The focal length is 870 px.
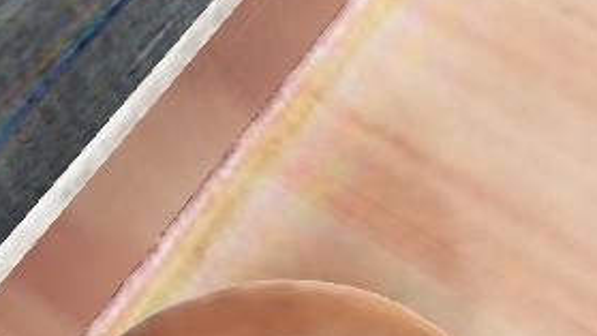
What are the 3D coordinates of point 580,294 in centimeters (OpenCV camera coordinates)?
(3.5, 1.6, 10.5)

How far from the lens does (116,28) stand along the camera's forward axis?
20.1 cm

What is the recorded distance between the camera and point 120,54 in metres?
0.208

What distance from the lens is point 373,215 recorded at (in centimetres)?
11.1

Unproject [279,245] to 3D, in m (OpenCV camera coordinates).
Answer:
(-0.002, 0.010, 0.110)

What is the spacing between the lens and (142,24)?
0.210 metres

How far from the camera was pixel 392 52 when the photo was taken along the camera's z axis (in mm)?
121

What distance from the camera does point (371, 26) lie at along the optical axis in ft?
0.403

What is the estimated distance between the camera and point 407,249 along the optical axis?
0.356 ft

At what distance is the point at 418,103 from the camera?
117 mm

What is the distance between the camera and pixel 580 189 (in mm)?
111
